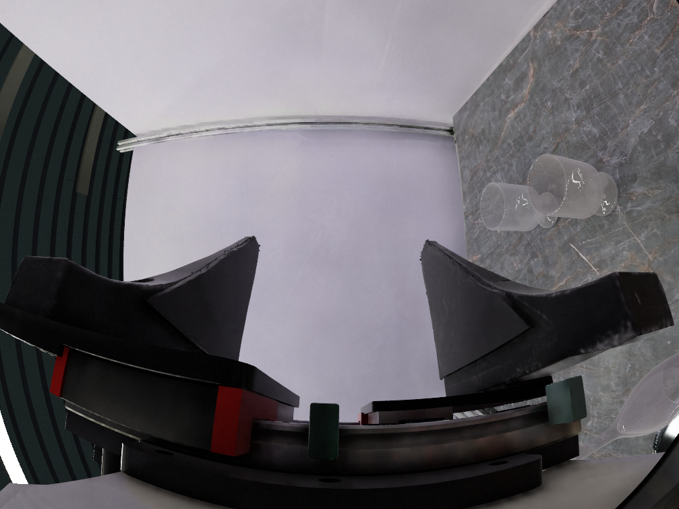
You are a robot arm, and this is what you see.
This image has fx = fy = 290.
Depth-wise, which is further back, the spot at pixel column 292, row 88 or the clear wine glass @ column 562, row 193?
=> The spot at pixel column 292, row 88.
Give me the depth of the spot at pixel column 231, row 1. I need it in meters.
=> About 0.316 m.
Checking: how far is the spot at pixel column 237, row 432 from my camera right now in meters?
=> About 0.025 m.
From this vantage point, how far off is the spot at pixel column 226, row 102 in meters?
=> About 0.624 m.
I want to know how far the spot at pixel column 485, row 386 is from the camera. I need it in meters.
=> About 0.081 m.
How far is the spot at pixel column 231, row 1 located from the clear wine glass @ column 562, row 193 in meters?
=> About 0.555 m.
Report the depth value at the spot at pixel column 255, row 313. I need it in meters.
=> About 0.704 m.
